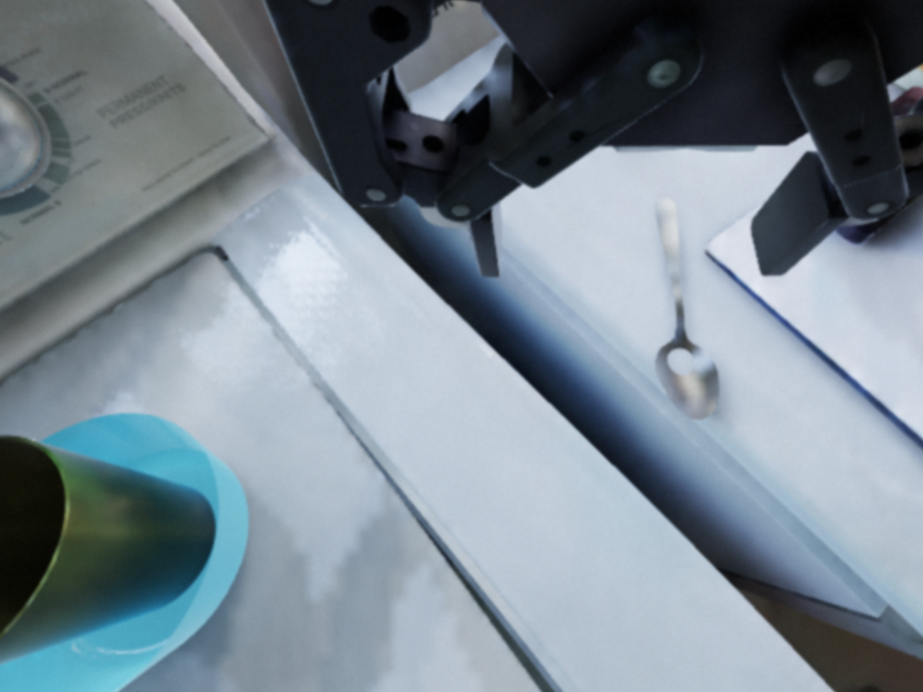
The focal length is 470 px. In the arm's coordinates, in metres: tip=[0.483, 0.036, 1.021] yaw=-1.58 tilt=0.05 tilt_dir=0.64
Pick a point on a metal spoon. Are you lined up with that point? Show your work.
Metal spoon: at (701, 386)
Going straight down, the gripper lands at: (559, 480)
Error right in the image ≈ 0.060 m
Error up in the image ≈ -0.014 m, ignoring height (the point only appears above the landing spot because of the viewpoint)
Image right, in the arm's axes = (cos(yaw), sin(yaw)) = (cos(-1.58), sin(-1.58)) = (-0.009, -1.000)
Image up, in the arm's axes = (-sin(yaw), cos(yaw)) = (1.000, -0.009)
Move = error right * image right + error up * image up = 0.060 * (-0.009, -1.000) + (-0.014) * (1.000, -0.009) = (-0.015, -0.060) m
Target = tip + move = (0.483, 0.036) + (-0.015, -0.060) = (0.468, -0.024) m
Distance to move = sqrt((-0.015)^2 + (-0.060)^2) = 0.062 m
Lined up (within 0.02 m)? 0.062 >= 0.02, so no
